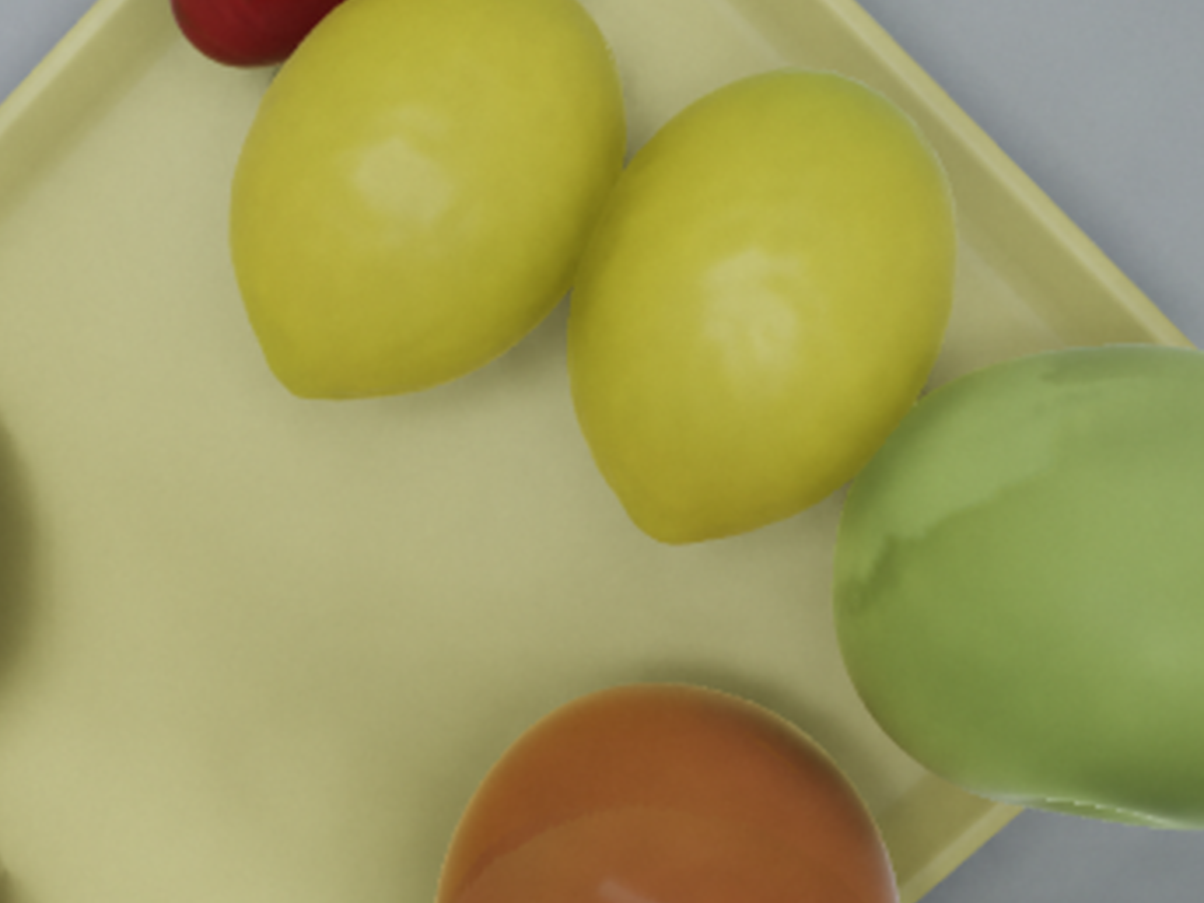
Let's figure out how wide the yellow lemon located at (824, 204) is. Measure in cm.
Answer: about 7.0 cm
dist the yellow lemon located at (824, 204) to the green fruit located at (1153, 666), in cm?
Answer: about 7.5 cm
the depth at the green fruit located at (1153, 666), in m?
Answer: about 0.178 m
